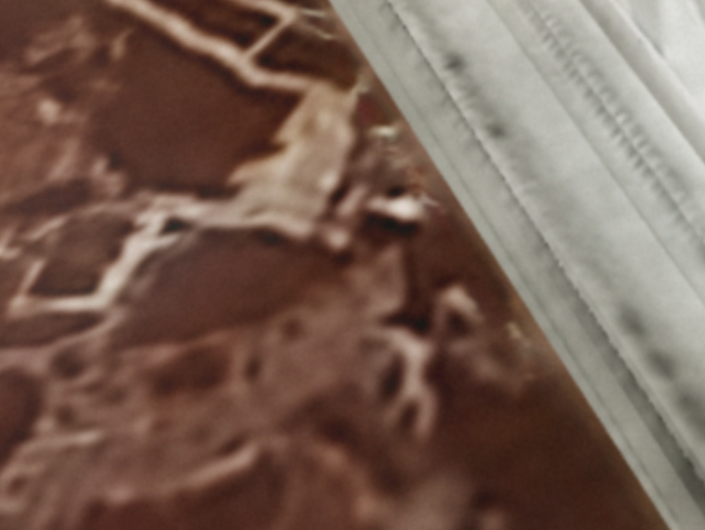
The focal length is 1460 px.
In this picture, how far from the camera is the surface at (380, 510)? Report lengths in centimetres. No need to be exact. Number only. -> 24
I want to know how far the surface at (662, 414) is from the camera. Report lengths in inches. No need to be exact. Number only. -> 11
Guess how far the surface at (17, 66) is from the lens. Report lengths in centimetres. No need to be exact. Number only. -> 30
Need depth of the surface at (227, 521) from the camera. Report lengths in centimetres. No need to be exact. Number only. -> 24
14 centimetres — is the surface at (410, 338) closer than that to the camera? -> no
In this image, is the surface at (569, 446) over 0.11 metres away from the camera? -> yes
